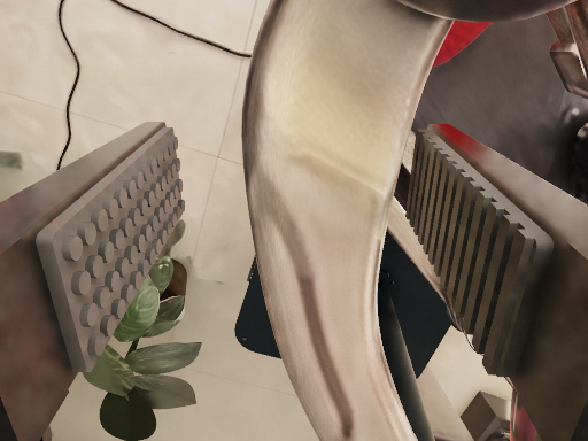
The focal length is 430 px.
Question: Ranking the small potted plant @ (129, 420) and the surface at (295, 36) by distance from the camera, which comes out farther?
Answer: the small potted plant @ (129, 420)

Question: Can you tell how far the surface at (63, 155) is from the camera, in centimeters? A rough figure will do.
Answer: 120 cm

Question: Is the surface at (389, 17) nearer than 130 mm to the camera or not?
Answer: yes

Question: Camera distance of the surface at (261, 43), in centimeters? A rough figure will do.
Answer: 8 cm

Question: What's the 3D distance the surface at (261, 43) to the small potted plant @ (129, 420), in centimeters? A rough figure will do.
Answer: 119 cm

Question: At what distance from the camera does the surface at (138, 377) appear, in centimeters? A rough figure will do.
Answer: 101 cm

